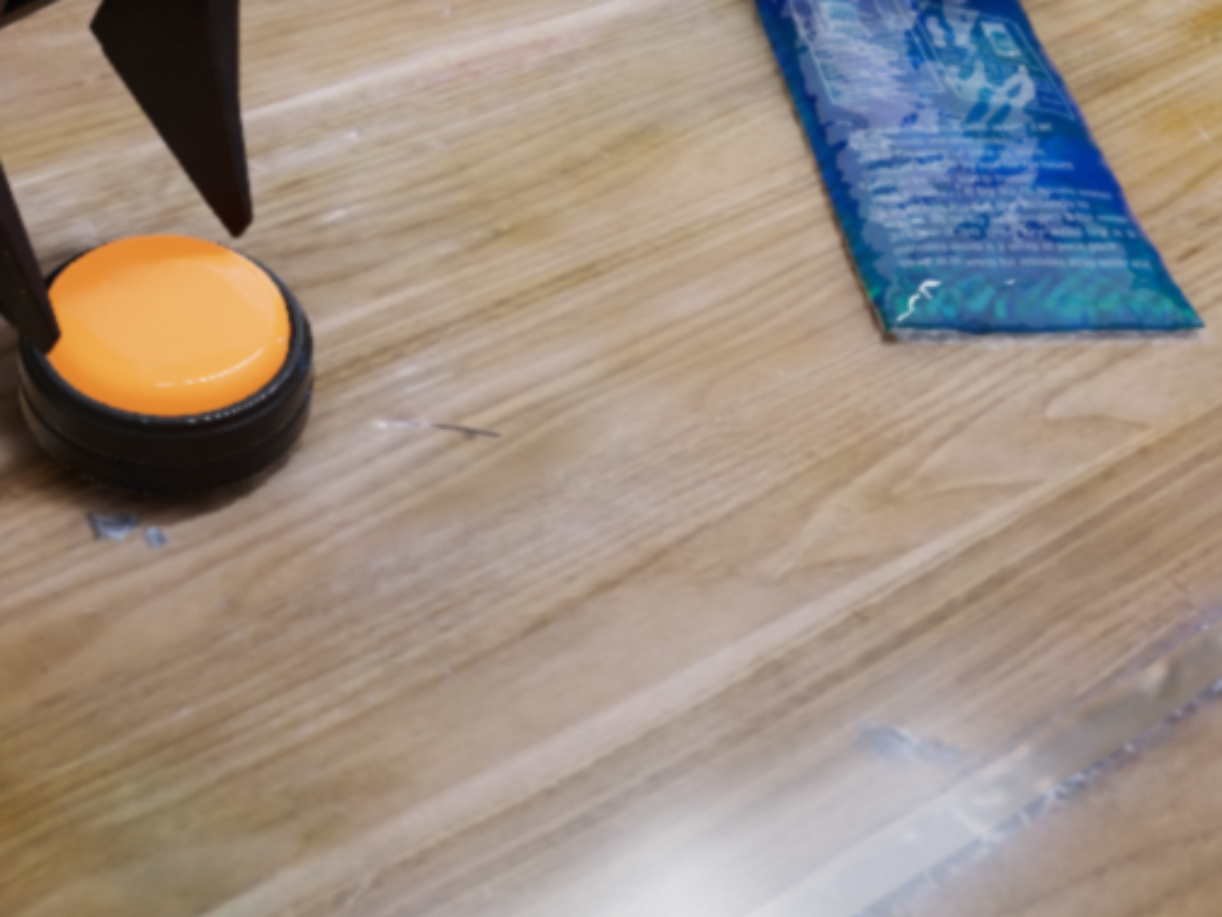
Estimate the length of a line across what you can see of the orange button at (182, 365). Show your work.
True span: about 8.7 cm
Opposite edges: (17, 365), (312, 365)
Span in pixels = 312 - 17 = 295 px
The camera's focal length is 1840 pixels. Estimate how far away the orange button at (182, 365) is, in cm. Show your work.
Depth = focal length * true span / span in pixels = 1840 * 8.7 / 295 = 54.3 cm
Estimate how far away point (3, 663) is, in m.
0.510
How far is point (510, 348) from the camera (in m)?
0.611
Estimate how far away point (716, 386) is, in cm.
61.2
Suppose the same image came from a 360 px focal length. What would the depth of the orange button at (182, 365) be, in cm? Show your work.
Depth = focal length * true span / span in pixels = 360 * 8.7 / 295 = 10.6 cm
